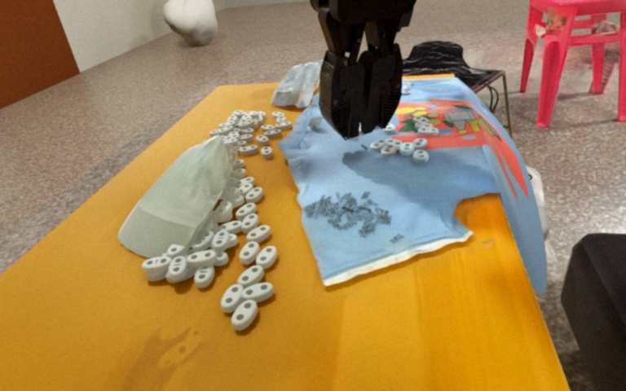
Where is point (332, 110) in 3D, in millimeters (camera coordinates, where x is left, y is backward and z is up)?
(-19, -422, 84)

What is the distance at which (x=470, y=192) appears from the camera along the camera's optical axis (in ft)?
1.228

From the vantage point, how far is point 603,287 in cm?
65.6

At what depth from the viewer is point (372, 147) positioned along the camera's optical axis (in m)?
0.462

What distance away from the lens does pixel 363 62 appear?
1.405 feet

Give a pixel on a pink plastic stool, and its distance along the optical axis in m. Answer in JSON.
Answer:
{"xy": [562, 38], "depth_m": 1.569}

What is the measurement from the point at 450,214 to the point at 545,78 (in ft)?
5.177

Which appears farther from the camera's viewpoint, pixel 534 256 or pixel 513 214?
pixel 534 256

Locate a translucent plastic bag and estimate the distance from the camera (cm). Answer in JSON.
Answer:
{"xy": [285, 94], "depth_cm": 60.5}

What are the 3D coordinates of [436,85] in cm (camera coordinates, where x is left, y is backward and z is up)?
(-18.1, -63.0, 16.1)

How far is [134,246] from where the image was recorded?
353 mm

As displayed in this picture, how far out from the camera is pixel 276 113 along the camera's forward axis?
0.587m

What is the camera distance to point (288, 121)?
0.556 metres

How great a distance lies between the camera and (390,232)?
337mm

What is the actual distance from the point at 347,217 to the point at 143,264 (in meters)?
0.163

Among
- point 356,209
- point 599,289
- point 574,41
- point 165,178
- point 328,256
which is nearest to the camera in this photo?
point 328,256

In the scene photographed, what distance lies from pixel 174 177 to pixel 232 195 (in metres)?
0.054

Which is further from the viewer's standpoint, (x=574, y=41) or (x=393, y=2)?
(x=574, y=41)

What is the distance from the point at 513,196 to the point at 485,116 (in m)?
0.153
